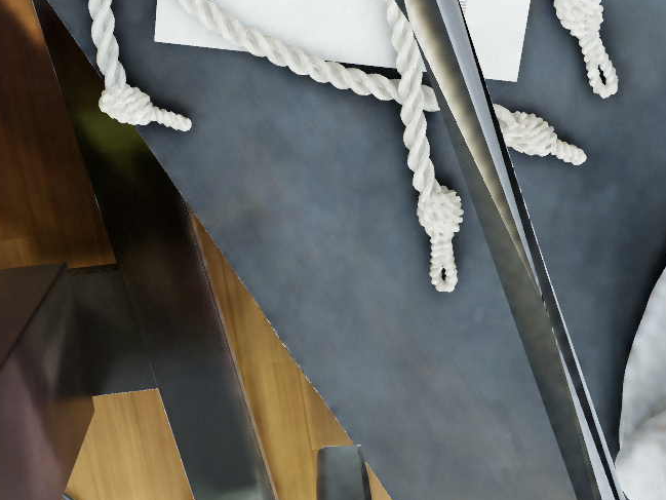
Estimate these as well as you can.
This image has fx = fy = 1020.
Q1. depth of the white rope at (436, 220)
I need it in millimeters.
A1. Estimated at 500 mm.

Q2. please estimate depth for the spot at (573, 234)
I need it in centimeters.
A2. 52.6 cm or so.

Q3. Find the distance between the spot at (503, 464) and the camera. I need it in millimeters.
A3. 567 mm from the camera.

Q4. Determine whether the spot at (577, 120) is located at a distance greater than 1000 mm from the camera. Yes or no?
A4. No.

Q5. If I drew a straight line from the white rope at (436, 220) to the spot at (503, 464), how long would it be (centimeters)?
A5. Somewhere around 15.5 cm.

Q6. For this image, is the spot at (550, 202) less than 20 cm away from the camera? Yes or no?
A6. No.

